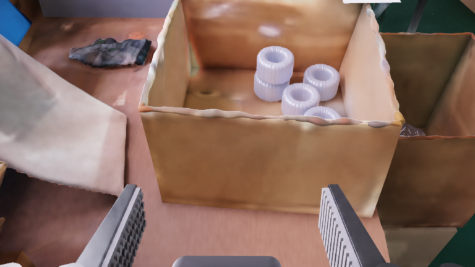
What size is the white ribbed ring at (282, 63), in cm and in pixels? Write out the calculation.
Real size: about 6.4 cm
Edge pixels: (256, 65), (293, 65)
Size in the image = 293 - 256 = 37 px
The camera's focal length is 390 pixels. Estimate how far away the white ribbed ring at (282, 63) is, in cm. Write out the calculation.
Depth = focal length * real size / size in the image = 390 * 6.4 / 37 = 67.5 cm
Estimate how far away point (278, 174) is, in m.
0.516
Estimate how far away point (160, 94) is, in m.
0.553
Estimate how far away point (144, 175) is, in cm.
62.5
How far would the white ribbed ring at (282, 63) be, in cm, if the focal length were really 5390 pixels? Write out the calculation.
Depth = focal length * real size / size in the image = 5390 * 6.4 / 37 = 932.3 cm
